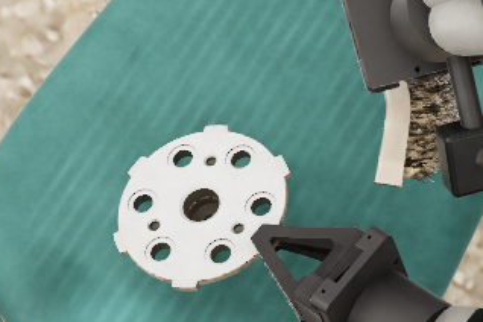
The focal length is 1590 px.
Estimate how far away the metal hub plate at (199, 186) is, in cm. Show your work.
Actual size ≈ 12.1 cm
Opposite edges: (156, 277), (243, 135)
Apparent size = √((243 − 156)² + (277 − 135)²) = 167 px
Depth = focal length × actual size ÷ apparent size = 1590 × 12.1 ÷ 167 = 115.2 cm
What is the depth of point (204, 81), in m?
1.23
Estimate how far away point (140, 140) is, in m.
1.21
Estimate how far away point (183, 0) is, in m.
1.25
